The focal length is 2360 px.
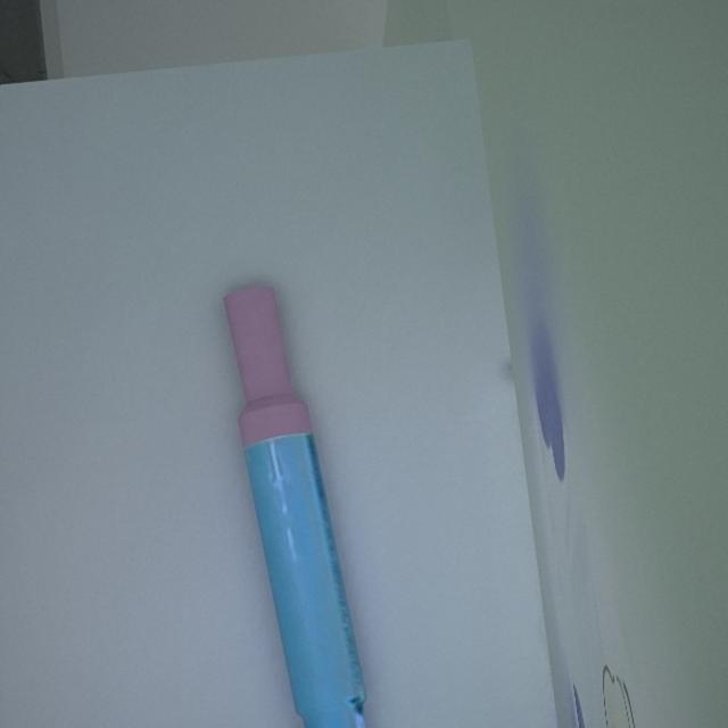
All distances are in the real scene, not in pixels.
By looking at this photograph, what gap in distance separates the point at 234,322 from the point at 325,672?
0.537 ft

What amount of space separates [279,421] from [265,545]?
5.6cm

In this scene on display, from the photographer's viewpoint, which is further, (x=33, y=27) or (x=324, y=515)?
(x=33, y=27)

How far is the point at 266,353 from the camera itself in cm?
106.5

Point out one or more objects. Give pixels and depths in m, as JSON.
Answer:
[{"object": "long blue tube", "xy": [278, 490], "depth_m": 1.049}]

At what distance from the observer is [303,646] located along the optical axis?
3.404 ft

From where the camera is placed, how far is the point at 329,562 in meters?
1.047

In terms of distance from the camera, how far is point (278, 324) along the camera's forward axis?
107.3 centimetres

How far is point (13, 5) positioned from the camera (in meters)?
1.635

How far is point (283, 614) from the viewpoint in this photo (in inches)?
41.12

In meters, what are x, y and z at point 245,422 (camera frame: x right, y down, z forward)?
(-0.053, 0.026, 1.060)

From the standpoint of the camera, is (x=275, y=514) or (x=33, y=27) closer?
(x=275, y=514)

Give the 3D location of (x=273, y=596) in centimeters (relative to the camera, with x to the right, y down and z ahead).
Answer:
(-4.0, 10.4, 105.2)

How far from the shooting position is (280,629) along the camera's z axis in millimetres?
1049

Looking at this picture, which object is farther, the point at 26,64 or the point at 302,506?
the point at 26,64

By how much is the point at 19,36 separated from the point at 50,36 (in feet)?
0.268

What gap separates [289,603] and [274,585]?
0.48 inches

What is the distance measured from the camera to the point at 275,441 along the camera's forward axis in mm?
1052
